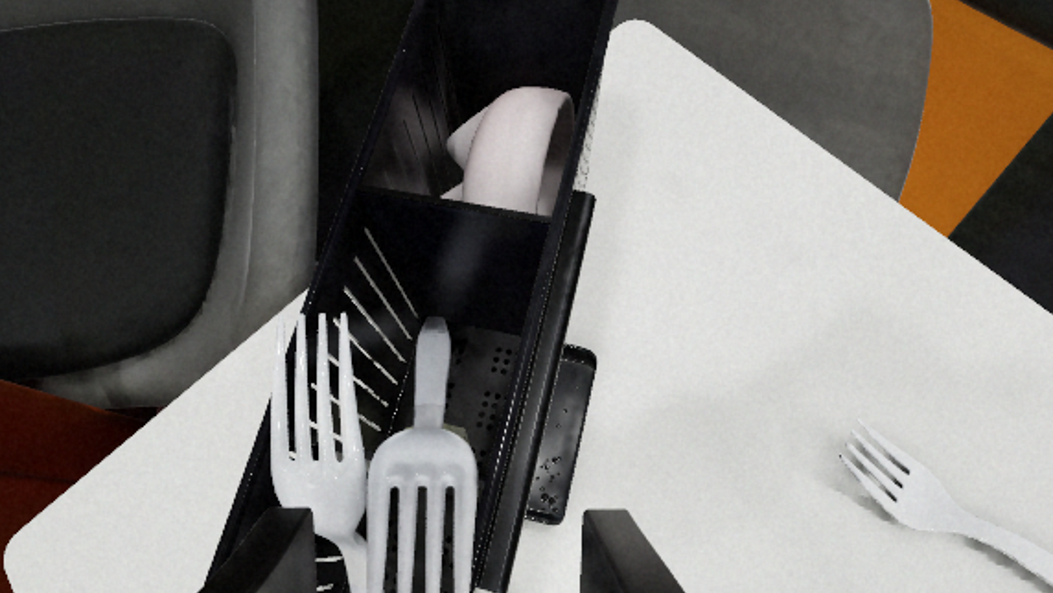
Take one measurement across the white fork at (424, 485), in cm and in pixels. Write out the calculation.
Real span ≈ 2.5 cm
Edge pixels: (368, 485), (476, 485)
Apparent span = 476 - 368 = 108 px
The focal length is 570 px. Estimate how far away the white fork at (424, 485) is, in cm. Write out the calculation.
Depth = focal length · real span / apparent span = 570 · 2.5 / 108 = 13.2 cm
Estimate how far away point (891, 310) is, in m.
0.251
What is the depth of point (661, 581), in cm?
7.0
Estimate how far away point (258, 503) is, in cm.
14.4
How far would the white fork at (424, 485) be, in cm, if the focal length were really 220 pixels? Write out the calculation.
Depth = focal length · real span / apparent span = 220 · 2.5 / 108 = 5.1 cm
